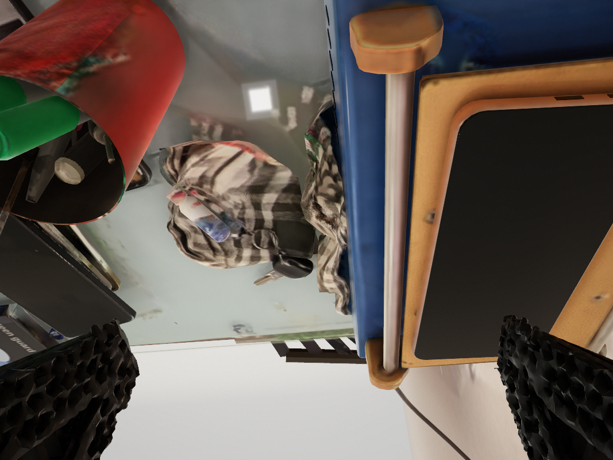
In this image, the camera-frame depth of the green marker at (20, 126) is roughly 126 millimetres.
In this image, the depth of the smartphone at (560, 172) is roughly 152 millimetres.
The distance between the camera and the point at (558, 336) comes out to 243 millimetres.
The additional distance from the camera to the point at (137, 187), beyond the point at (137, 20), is 99 millimetres.
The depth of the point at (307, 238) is 319 millimetres.
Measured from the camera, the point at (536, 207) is 164 millimetres away.
